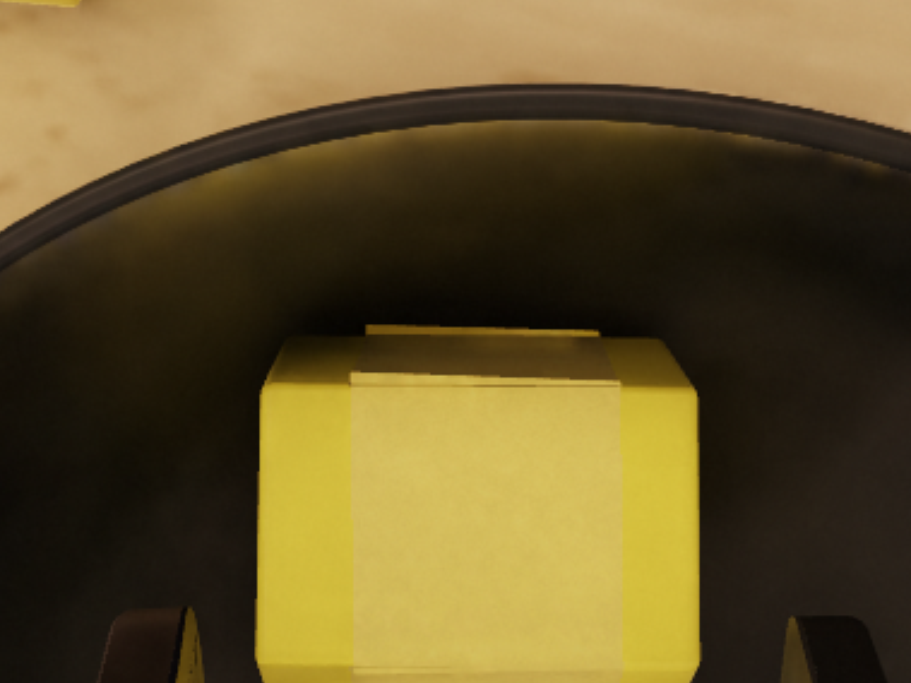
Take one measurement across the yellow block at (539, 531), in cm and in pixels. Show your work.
Physical size ~ 3.9 cm
Endpoints: (257, 531), (699, 531)
Apparent size = 699 - 257 = 442 px
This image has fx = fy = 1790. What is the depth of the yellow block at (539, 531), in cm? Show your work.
Depth = focal length * physical size / apparent size = 1790 * 3.9 / 442 = 15.8 cm
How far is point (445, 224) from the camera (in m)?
0.174
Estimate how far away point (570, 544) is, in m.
0.159
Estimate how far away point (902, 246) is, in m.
0.163
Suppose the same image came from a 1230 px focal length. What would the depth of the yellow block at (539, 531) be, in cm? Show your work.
Depth = focal length * physical size / apparent size = 1230 * 3.9 / 442 = 10.9 cm
